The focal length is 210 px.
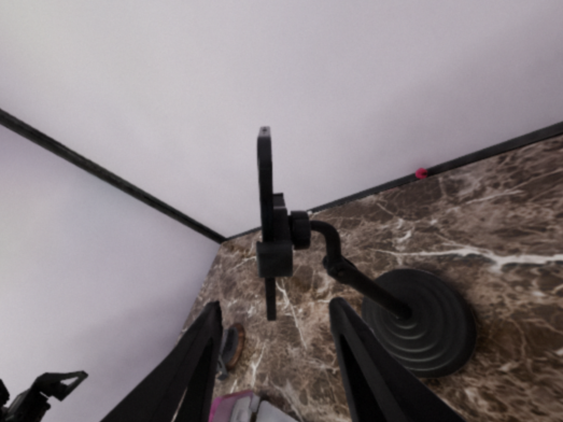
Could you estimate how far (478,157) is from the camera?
0.327 m

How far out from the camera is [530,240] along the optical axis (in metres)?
0.223

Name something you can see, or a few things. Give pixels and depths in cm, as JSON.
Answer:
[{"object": "tall black phone stand", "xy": [440, 321], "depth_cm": 22.0}]

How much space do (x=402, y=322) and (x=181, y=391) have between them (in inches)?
9.93

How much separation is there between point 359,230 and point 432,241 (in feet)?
0.373

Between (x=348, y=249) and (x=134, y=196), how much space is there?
0.796 metres

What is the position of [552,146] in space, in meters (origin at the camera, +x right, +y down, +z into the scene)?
(0.299, -0.071, 0.252)

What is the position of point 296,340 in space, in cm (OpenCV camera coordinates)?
(2.1, 21.8, 35.1)

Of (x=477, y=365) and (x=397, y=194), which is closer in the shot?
(x=477, y=365)

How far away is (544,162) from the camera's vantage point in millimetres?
250

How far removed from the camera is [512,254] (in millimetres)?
226

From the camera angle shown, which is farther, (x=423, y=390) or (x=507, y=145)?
(x=507, y=145)

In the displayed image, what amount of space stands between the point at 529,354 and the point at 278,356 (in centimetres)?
30.4

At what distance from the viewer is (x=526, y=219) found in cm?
23.4

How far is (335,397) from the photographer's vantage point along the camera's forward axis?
0.265 metres

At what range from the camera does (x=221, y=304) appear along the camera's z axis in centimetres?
60.5

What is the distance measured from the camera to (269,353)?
37.6 centimetres

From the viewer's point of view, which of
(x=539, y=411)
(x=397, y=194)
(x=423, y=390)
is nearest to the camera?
(x=423, y=390)
